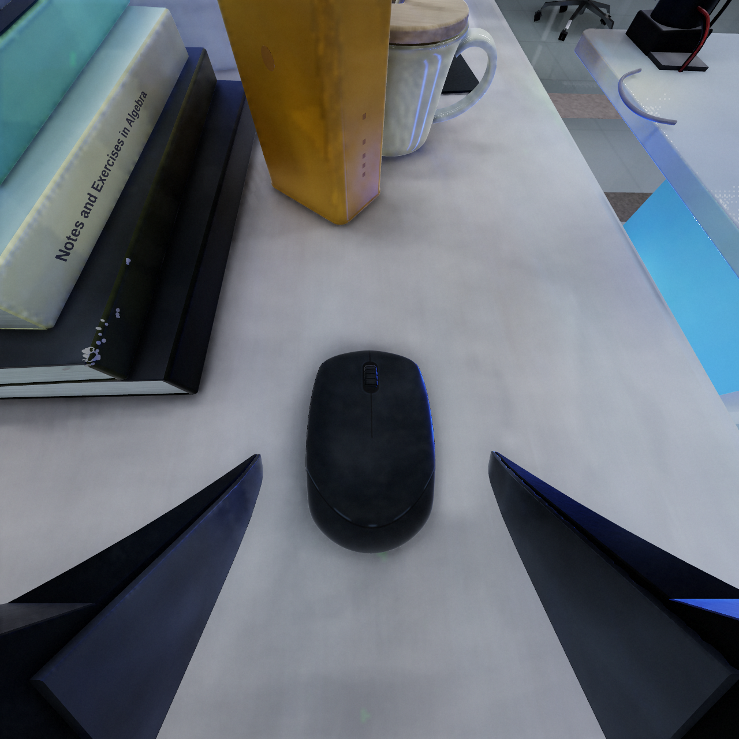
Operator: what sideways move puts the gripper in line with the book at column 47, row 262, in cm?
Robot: left 13.8 cm
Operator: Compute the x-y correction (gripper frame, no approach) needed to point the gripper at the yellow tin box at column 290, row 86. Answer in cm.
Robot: left 4.6 cm, up 16.6 cm
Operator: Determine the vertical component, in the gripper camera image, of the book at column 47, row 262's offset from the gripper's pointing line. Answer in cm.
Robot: up 7.5 cm
